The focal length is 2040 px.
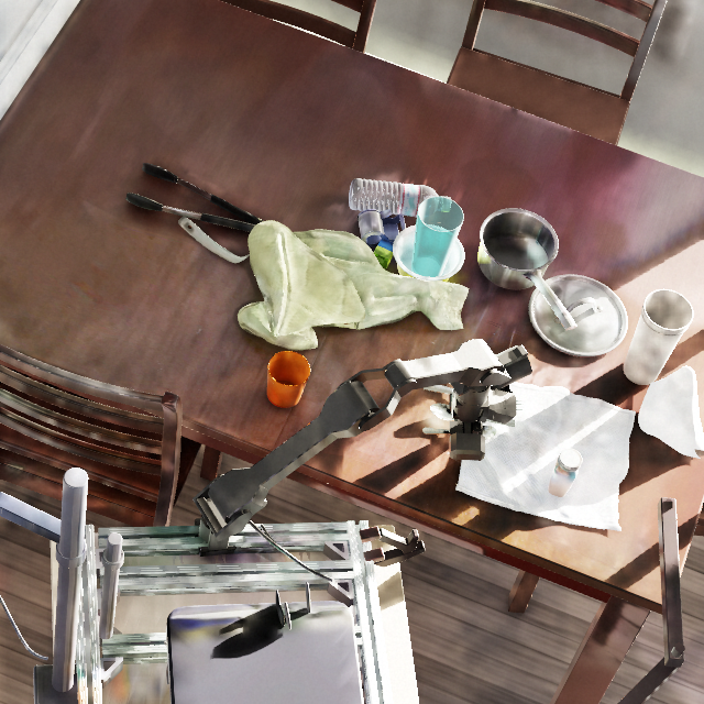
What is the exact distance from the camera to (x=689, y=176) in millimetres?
4150

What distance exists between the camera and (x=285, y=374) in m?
3.70

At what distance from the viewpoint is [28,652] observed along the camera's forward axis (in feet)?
13.64

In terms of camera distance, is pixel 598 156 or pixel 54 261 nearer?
pixel 54 261

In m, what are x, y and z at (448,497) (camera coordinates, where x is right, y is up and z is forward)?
(0.171, -0.259, 3.622)

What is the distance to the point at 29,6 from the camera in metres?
3.92

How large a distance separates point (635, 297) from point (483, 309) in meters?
0.31

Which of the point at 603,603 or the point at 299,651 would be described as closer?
the point at 299,651

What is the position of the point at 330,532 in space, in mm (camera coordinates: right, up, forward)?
(-37, -311, 3499)

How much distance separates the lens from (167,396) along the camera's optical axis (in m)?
3.42

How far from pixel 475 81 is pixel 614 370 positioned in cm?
104.4

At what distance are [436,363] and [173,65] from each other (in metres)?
1.06

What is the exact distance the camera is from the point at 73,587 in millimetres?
2996

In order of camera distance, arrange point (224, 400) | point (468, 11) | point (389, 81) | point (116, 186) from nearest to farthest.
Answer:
point (224, 400) < point (116, 186) < point (389, 81) < point (468, 11)

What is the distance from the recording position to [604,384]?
3.82 metres

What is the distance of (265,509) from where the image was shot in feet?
14.54

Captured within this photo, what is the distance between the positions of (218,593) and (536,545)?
0.58 m
